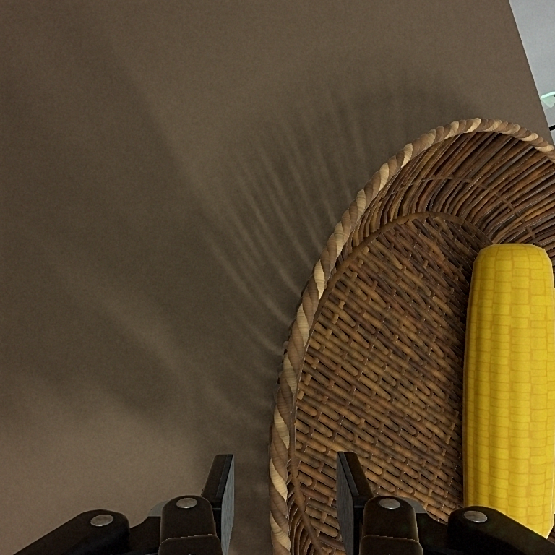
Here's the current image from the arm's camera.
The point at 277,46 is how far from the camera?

That's 21.6 cm.

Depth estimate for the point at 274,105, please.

Looks like 21.6 cm.

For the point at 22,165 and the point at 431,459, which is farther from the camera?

It's the point at 431,459.

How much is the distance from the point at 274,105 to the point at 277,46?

Estimated: 2.5 cm.

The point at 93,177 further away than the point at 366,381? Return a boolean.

False

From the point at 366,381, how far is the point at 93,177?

My estimate is 14.9 cm.

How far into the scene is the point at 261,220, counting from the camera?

Around 21.2 cm.

